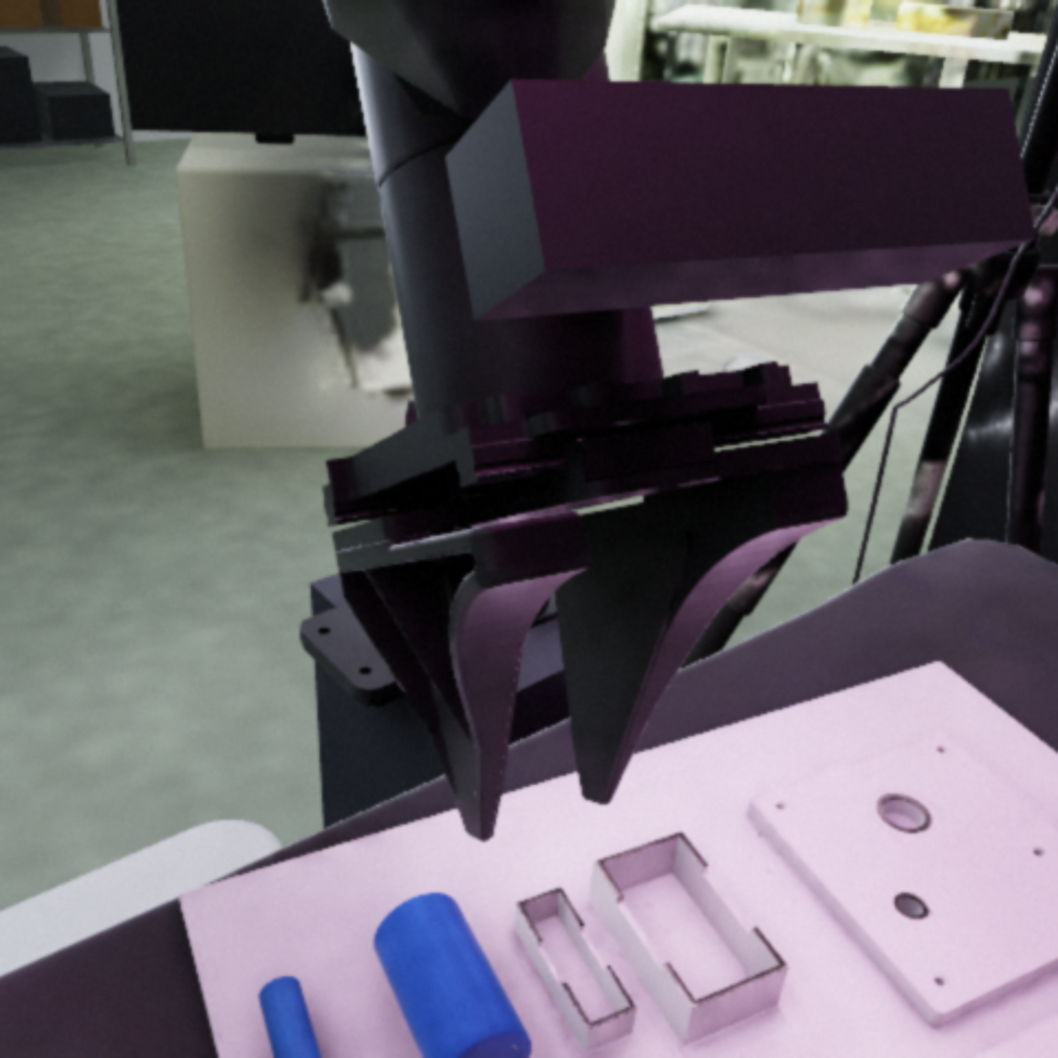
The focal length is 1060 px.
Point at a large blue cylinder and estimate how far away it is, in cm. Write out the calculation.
Location: (413, 953)
Edge pixels: (401, 1012), (491, 967)
Span in pixels = √((491 − 401)² + (1012 − 967)²) = 101 px
True span ≈ 3.2 cm
Depth = focal length × true span / span in pixels = 1060 × 3.2 / 101 = 33.6 cm
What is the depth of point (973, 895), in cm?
40.5
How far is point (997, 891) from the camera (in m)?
0.407
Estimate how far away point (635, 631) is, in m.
0.256
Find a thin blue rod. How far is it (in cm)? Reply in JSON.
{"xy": [278, 1012], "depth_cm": 34.2}
